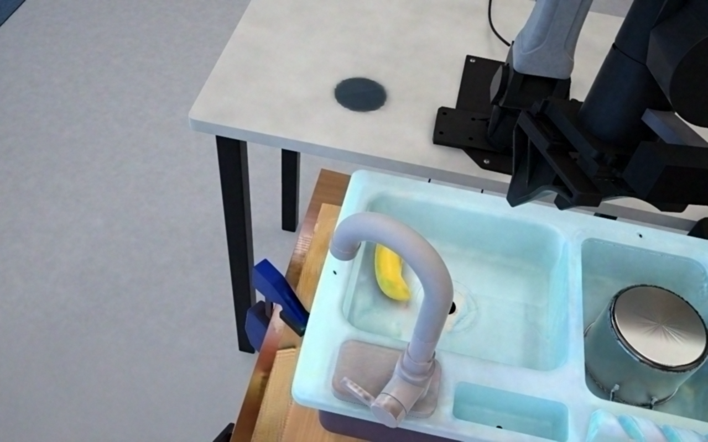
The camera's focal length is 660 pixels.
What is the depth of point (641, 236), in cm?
65.1
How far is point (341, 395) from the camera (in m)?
0.511
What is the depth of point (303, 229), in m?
0.740
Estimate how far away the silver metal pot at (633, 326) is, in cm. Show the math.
Actual size ≈ 10.9 cm
Edge pixels: (602, 390), (685, 299)
Size in the image = √((685 - 602)² + (390 - 299)²) = 123 px
Distance = focal length · actual size / size in the image = 660 · 10.9 / 123 = 58.5 cm
